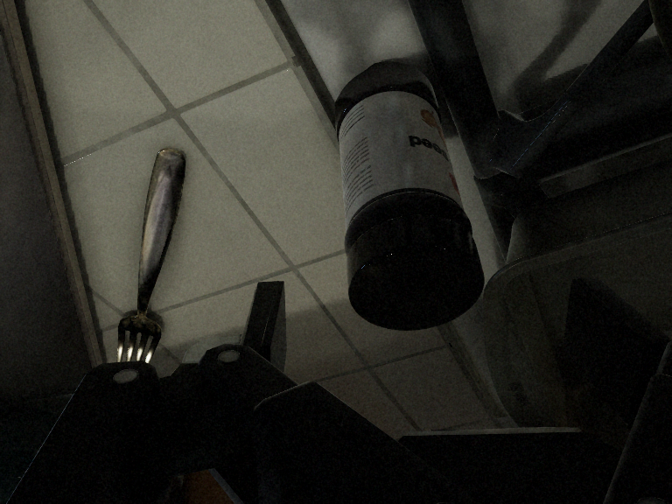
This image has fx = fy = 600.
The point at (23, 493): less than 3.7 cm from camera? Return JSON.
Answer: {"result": false}
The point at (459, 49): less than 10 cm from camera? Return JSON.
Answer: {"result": false}
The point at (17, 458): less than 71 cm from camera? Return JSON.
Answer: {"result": true}
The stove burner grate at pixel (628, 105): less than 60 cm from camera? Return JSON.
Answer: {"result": true}
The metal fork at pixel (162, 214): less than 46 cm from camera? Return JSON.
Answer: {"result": true}
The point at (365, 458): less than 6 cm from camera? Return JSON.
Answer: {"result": false}
